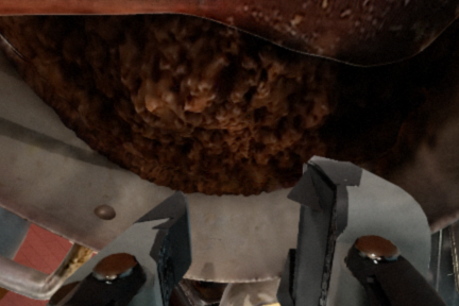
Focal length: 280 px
how far should the hand go to the side and up or down to be in front of the spot at x=89, y=231
Roughly is fine.
Approximately 8 centimetres to the left and 3 centimetres down.
Side offset from my fingertips to the spot at x=27, y=132? Roughly is fine.
About 13 centimetres to the left, I think.
How far ahead along the tool axis is the spot at x=27, y=132 from the TCP? Roughly is fine.
Still 7 centimetres.
